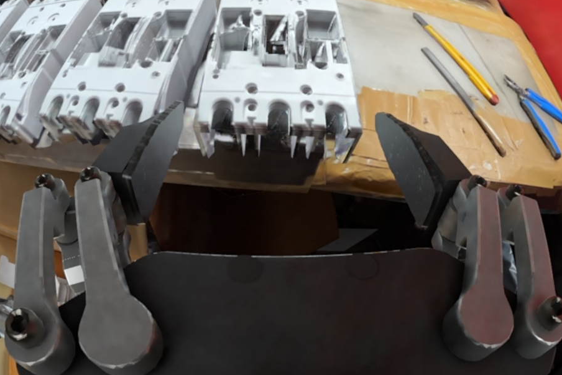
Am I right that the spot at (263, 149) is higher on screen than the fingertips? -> No
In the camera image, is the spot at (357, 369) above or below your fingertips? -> Below
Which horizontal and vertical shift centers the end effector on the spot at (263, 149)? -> Left by 0.7 centimetres / down by 3.6 centimetres
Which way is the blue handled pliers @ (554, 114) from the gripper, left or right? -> Right
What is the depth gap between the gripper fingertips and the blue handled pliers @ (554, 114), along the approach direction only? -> 12.5 centimetres
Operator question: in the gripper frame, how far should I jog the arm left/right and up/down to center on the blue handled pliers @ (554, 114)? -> Right by 37.7 centimetres / down by 4.1 centimetres
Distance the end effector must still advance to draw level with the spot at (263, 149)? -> 2.1 centimetres
